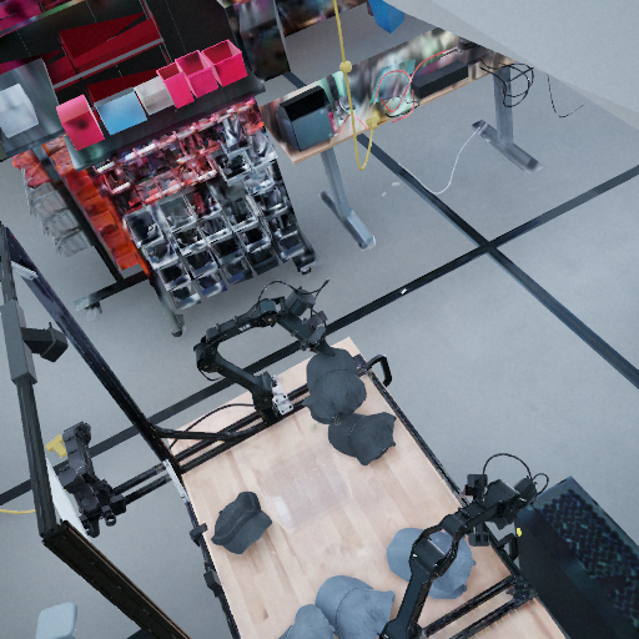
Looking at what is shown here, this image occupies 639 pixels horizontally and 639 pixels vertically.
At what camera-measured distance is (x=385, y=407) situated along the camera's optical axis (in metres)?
2.299

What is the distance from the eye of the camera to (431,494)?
2.045 metres

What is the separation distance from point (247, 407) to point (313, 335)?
1.846 feet

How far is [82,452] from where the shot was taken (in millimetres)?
2284

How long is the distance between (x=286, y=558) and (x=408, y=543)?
367 mm

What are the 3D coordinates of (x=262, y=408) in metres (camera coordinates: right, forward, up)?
(-0.187, 2.292, -0.294)

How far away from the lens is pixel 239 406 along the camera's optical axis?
246.3cm

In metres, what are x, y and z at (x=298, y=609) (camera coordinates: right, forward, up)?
(-0.056, 1.899, -0.793)

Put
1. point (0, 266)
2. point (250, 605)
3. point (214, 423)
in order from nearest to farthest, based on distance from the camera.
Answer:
point (0, 266)
point (250, 605)
point (214, 423)

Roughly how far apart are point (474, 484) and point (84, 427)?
51.36 inches

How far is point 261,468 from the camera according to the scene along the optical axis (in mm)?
2256

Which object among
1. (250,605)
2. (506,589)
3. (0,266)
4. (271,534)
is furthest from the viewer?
(271,534)

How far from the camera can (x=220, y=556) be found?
208.1 cm

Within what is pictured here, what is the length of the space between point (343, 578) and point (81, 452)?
0.936 m

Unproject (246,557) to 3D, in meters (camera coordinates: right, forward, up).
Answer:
(-0.216, 2.057, -0.704)

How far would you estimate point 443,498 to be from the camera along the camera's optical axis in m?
2.028

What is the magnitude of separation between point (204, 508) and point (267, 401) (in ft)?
1.289

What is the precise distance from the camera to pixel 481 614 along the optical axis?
178.6 cm

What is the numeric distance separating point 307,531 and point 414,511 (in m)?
0.324

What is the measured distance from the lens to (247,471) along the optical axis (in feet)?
7.424

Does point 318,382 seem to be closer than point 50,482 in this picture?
No

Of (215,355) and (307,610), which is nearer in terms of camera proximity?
(307,610)

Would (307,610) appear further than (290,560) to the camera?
No
